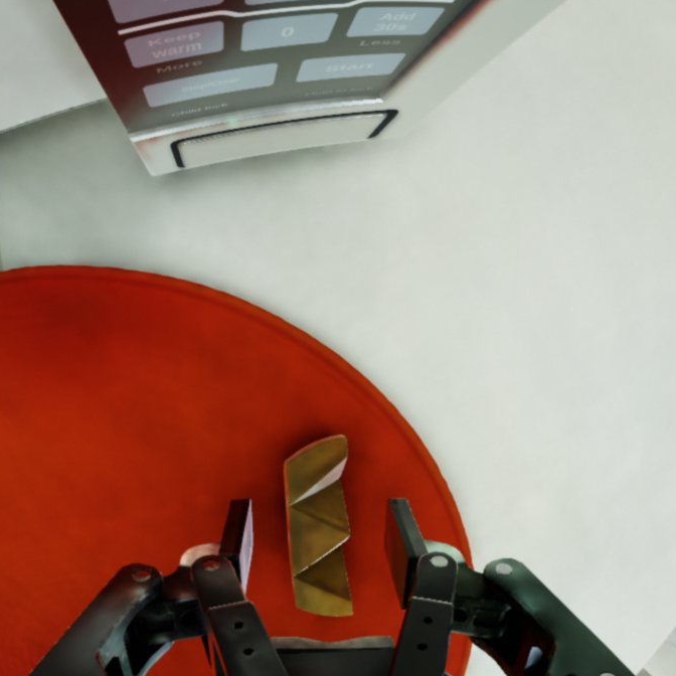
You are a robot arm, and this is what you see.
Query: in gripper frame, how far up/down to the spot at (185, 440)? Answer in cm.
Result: 2.4 cm up.
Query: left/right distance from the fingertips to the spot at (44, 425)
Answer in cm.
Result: 10.7 cm to the left.
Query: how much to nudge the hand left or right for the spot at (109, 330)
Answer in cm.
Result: 7.9 cm to the left.
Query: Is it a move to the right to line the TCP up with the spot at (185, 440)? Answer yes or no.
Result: No.
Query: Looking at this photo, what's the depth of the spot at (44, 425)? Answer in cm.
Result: 19.0 cm.
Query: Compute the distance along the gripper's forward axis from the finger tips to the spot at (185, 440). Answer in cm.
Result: 1.8 cm.
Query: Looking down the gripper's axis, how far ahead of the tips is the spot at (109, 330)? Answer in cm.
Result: 2.1 cm.
